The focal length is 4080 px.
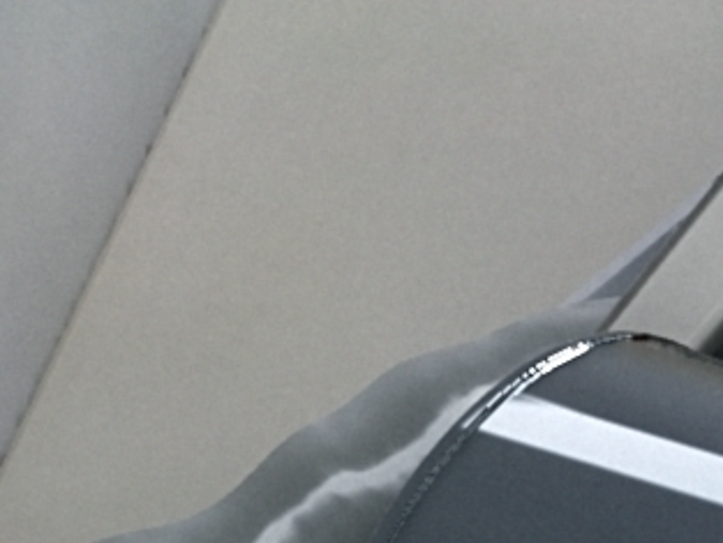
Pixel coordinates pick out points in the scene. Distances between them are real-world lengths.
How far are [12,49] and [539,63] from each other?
0.088m

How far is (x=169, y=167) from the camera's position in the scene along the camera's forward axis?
0.535 metres

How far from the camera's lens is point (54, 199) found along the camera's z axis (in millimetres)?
506

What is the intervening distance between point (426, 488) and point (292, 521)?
0.041m

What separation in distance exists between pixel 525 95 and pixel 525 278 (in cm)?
3.8

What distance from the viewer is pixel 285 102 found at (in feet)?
1.783

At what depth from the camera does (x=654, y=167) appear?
1.723 feet

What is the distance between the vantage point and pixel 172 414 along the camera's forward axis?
49.6cm

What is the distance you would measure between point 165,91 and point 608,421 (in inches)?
10.42

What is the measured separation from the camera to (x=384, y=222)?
52.1cm

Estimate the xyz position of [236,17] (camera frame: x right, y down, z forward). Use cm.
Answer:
(-1.7, -3.5, 56.0)

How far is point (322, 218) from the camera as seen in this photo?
20.60 inches

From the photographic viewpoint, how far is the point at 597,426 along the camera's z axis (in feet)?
0.943

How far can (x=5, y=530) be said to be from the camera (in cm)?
48.2

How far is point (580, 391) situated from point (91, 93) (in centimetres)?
23.2

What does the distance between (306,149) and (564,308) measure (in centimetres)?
19.1

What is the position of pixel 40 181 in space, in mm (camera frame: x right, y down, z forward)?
(-39, -11, 500)

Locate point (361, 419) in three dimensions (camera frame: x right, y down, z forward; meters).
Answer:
(0.000, 0.012, 0.334)
